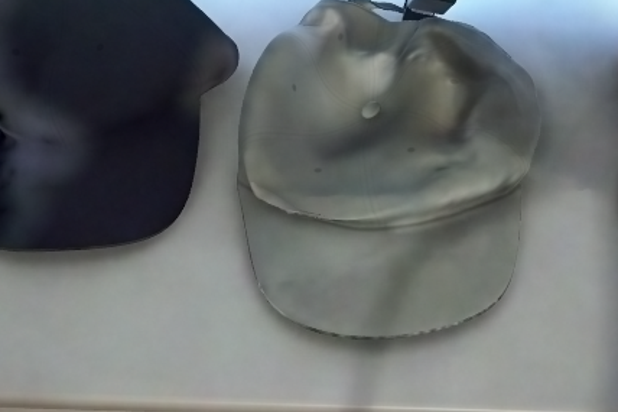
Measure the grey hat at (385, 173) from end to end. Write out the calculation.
Actual span ≈ 18.4 cm
Edge pixels: (238, 146), (521, 199)
Span in pixels = sqrt((521 - 238)^2 + (199 - 146)^2) = 288 px
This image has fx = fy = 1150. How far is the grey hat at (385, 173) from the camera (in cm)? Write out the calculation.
Depth = focal length * actual span / span in pixels = 1150 * 18.4 / 288 = 73.5 cm
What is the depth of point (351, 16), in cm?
83.7
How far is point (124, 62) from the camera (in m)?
0.742
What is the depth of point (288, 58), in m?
0.782
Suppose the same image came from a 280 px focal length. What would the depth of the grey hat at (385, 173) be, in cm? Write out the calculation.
Depth = focal length * actual span / span in pixels = 280 * 18.4 / 288 = 17.9 cm
